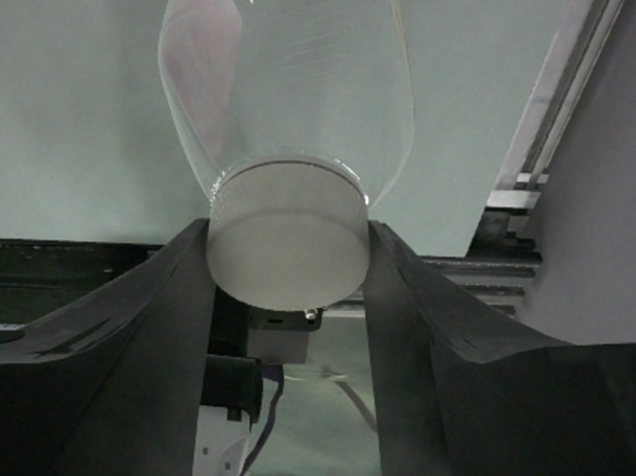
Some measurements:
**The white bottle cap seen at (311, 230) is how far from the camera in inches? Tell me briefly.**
5.2 inches, roughly.

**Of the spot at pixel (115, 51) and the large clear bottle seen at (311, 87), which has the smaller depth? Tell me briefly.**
Pretty sure it's the large clear bottle seen at (311, 87).

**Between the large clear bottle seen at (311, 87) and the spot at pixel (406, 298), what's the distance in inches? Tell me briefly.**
About 2.7 inches apart.

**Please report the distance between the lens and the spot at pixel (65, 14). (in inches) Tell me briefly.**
14.0 inches or so.

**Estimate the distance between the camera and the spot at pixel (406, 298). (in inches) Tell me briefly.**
The camera is 4.0 inches from the spot at pixel (406, 298).

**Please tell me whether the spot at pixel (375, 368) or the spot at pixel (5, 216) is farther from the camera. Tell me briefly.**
The spot at pixel (5, 216) is further.

